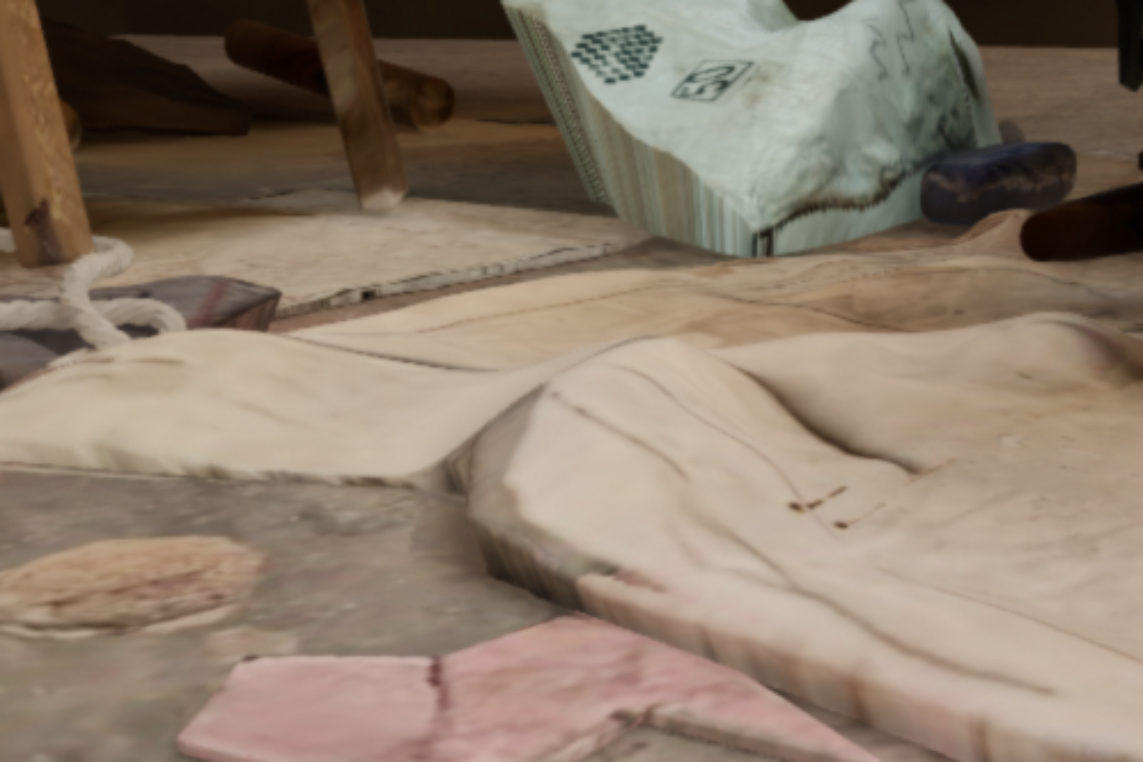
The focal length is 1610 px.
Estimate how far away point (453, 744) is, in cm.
32.9
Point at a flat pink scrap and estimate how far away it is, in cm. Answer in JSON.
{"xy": [549, 717], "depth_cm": 34.1}
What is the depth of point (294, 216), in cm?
101.8
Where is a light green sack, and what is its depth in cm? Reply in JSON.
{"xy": [756, 125], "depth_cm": 88.9}
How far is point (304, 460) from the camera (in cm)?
51.8
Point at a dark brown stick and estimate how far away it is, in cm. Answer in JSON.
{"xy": [1134, 221], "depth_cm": 81.8}
